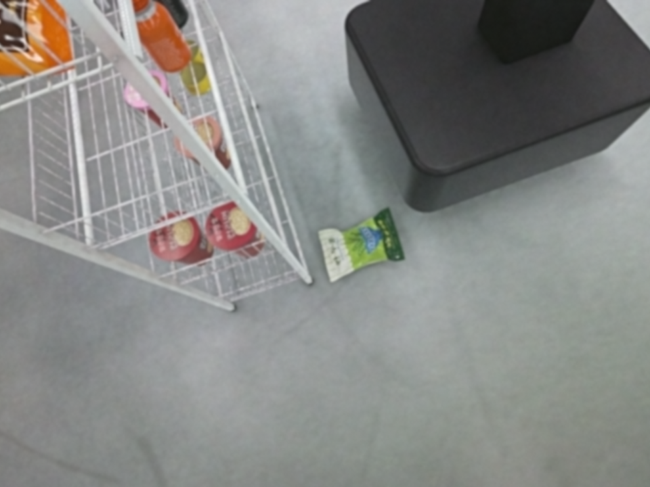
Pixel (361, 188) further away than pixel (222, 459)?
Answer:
Yep.
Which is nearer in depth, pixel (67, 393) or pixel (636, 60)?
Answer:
Pixel (636, 60).
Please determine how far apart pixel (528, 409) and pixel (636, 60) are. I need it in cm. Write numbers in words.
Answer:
Eighty-six centimetres.
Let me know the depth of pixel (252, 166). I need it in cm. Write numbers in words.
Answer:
One hundred twenty-six centimetres.
